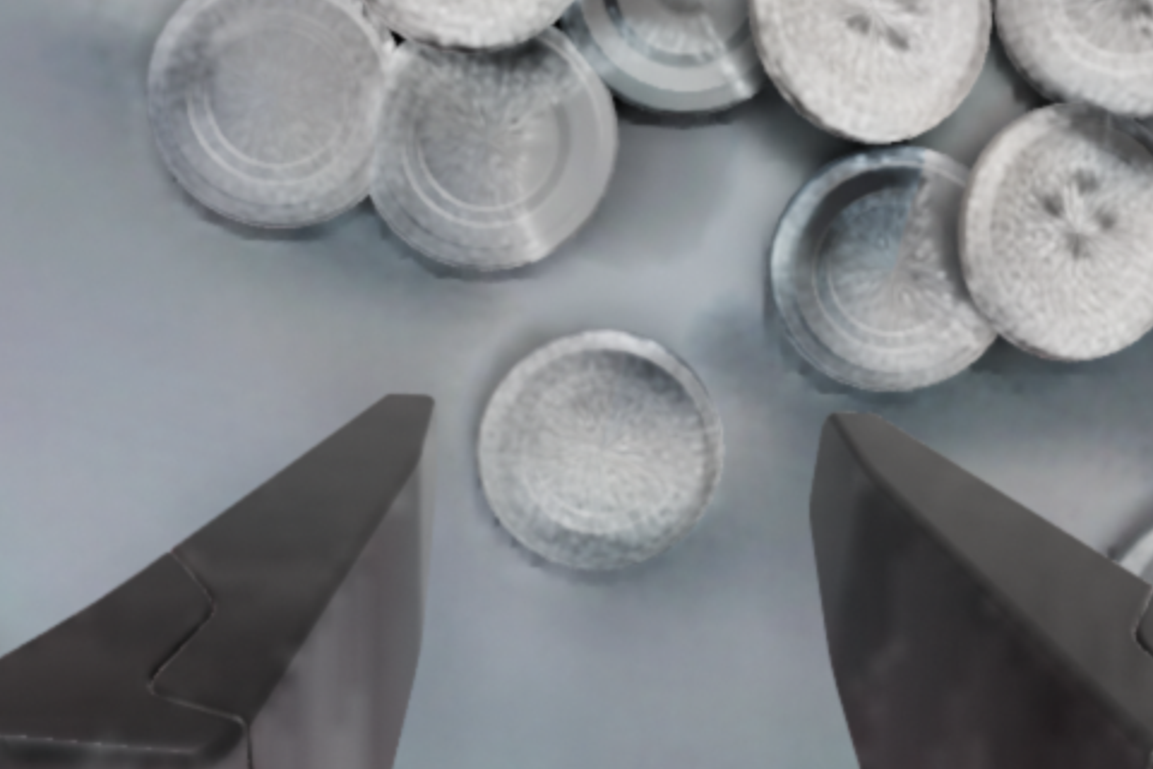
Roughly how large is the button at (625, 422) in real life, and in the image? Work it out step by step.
True span ≈ 2.5 cm
Endpoints: (513, 535), (686, 361)
Span in pixels = √((686 − 513)² + (535 − 361)²) = 245 px
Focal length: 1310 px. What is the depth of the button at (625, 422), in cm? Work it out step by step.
Distance = focal length × true span / span in pixels = 1310 × 2.5 / 245 = 13.4 cm
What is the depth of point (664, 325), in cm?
13.4
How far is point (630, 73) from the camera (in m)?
0.126
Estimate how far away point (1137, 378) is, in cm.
13.6
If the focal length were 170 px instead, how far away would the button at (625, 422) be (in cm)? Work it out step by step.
Distance = focal length × true span / span in pixels = 170 × 2.5 / 245 = 1.7 cm
